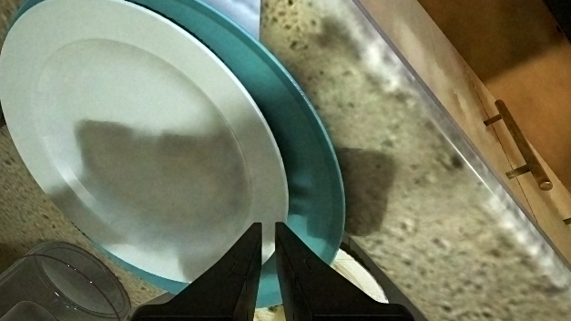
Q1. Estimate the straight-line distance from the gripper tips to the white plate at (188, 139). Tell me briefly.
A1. Distance is 9.2 centimetres.

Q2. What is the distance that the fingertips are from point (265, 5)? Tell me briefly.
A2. 11.3 centimetres, roughly.

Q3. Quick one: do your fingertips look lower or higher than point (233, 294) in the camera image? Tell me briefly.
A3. The fingertips are higher in the camera image.

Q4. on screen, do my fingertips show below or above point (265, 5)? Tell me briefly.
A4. The fingertips appear below point (265, 5) in the image.

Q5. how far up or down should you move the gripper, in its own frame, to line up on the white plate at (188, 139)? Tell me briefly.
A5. The gripper should go 1.1 centimetres up.

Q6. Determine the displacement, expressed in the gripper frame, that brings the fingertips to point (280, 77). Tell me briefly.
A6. Point (280, 77) is 0.7 centimetres right, 6.3 centimetres up and 4.1 centimetres forward.

